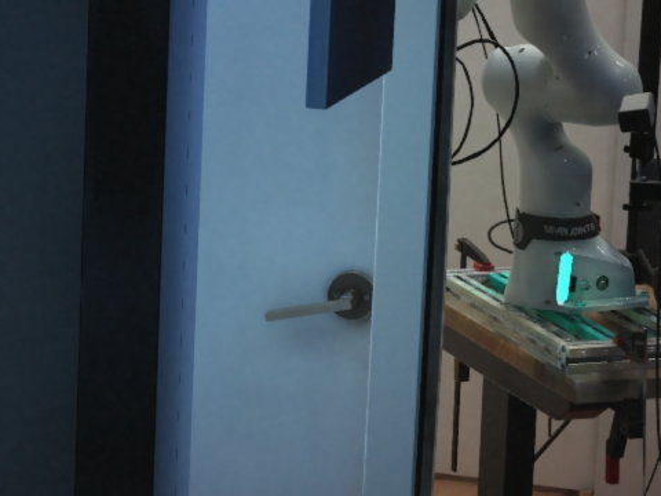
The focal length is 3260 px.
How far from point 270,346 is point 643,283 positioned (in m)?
1.191

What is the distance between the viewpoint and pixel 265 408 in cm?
432.6

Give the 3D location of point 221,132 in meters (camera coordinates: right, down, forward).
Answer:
(-0.143, -0.150, 4.257)

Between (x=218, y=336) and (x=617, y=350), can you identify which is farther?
(x=617, y=350)

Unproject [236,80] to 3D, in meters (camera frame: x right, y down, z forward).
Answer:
(-0.123, -0.217, 4.238)

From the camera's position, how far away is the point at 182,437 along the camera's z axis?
10.280ft

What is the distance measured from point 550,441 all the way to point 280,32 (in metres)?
1.536

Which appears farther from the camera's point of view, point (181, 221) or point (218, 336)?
point (218, 336)

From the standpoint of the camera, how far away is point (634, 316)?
5.018 metres

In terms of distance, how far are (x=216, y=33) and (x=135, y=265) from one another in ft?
4.095

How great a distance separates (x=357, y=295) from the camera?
4245 millimetres

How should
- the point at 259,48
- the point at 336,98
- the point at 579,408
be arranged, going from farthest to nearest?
the point at 579,408, the point at 259,48, the point at 336,98

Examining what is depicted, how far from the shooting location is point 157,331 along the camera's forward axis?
3.025 m

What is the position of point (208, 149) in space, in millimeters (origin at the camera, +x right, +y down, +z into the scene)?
(-159, -129, 4265)

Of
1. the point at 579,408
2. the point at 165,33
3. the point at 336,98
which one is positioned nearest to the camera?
the point at 165,33

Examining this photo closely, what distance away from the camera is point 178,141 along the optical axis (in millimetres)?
3023

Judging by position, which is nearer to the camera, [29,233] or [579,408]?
[29,233]

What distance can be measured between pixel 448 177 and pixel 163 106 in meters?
1.233

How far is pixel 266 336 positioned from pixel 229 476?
201 mm

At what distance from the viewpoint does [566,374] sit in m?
4.763

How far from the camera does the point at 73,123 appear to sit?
10.107 feet

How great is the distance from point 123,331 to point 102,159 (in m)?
0.163

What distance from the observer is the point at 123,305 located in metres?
3.029
